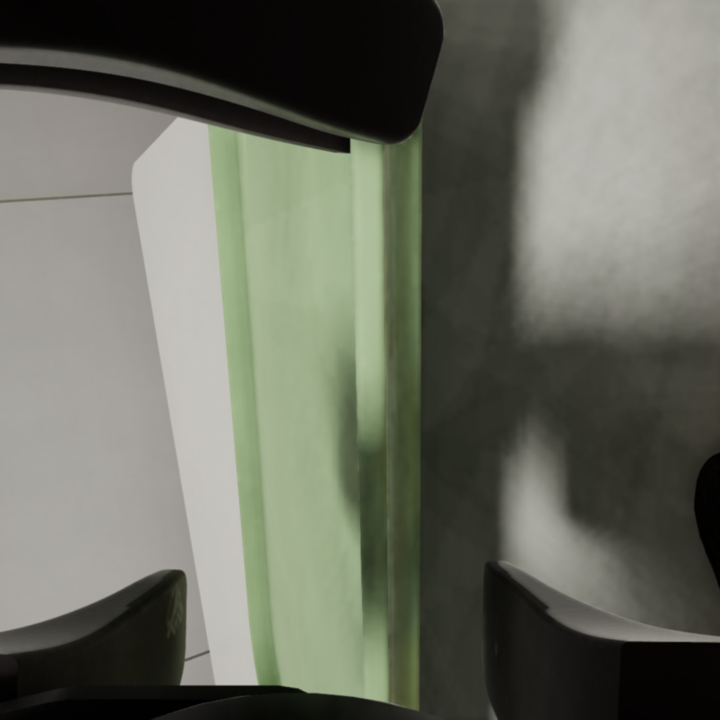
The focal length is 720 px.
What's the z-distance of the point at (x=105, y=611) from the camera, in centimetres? 11.4 centimetres.
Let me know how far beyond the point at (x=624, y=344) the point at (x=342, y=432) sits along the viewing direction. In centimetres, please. 3.3 centimetres.
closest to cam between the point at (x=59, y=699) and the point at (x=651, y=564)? The point at (x=59, y=699).
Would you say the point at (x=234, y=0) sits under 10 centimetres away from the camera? Yep.
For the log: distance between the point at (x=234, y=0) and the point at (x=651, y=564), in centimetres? 15.1 centimetres.
